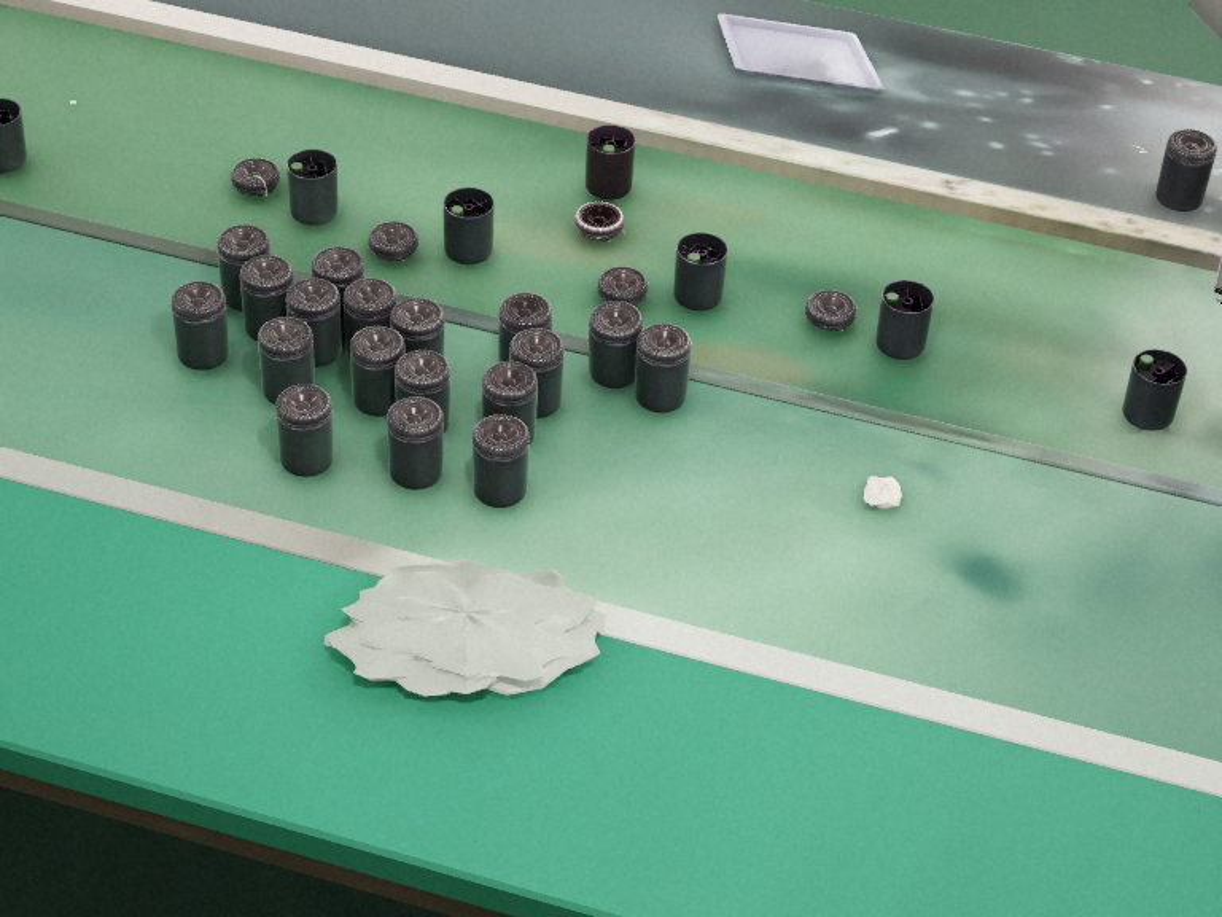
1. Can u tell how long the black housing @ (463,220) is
Physically, the black housing @ (463,220) is about 0.3 ft in length.
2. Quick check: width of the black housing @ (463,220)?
Side to side, the width of the black housing @ (463,220) is about 0.2 ft.
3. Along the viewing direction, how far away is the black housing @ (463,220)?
The range from the camera to the black housing @ (463,220) is 9.5 ft.
